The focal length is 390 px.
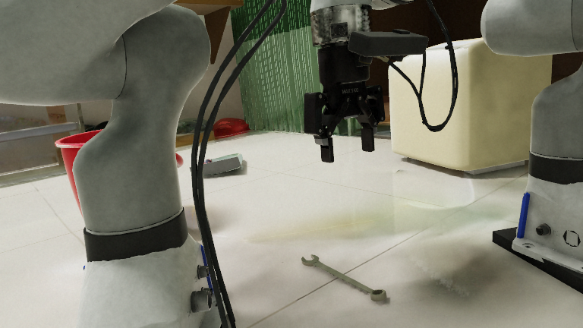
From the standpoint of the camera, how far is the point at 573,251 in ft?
1.705

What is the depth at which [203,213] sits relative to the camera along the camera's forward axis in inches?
14.20

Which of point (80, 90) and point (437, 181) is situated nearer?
point (80, 90)

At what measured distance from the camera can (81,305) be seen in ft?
1.311

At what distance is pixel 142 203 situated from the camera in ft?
1.374

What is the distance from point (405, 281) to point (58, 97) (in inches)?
18.95

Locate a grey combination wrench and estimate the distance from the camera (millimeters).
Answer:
[382, 293], 506 millimeters

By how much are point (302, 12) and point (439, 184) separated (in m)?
1.203

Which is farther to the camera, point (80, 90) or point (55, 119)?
point (55, 119)

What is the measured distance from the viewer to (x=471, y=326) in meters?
0.444

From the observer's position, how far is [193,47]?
450 mm

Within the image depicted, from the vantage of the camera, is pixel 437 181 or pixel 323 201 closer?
pixel 323 201

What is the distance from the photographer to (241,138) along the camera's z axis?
2.103 meters

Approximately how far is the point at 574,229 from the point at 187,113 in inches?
83.02

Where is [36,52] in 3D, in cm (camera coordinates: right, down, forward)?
(-21.8, -9.5, 33.4)

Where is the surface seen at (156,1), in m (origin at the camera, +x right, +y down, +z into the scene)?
(-0.115, -0.139, 0.333)

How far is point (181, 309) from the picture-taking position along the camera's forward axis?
398 mm

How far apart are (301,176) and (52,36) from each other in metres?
0.893
